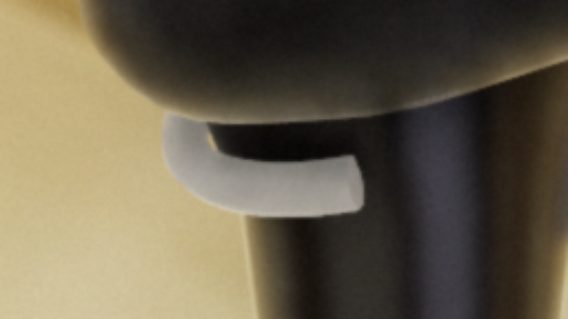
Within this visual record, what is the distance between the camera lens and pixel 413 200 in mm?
116

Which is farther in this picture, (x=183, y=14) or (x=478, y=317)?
(x=478, y=317)

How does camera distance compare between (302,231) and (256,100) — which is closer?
(256,100)

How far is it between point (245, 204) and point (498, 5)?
0.110 ft

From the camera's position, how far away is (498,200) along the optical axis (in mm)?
119

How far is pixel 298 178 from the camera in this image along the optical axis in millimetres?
112

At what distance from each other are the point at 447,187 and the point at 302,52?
0.027 meters

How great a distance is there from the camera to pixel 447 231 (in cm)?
11.9

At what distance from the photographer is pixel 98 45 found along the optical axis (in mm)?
111

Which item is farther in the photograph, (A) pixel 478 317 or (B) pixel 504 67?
(A) pixel 478 317

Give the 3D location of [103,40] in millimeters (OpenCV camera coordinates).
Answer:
(-14, -9, 108)

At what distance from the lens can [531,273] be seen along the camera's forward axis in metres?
0.126

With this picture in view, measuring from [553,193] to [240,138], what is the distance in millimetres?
29

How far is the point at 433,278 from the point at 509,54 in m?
0.033

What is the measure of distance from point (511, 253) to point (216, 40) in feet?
0.131

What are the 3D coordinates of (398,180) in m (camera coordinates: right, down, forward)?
(0.010, 0.002, 0.115)

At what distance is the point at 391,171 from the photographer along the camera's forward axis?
114mm

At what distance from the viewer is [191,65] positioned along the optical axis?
99 mm

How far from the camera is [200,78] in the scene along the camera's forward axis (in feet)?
0.328

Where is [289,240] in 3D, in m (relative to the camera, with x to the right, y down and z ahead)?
(0.001, 0.007, 0.123)
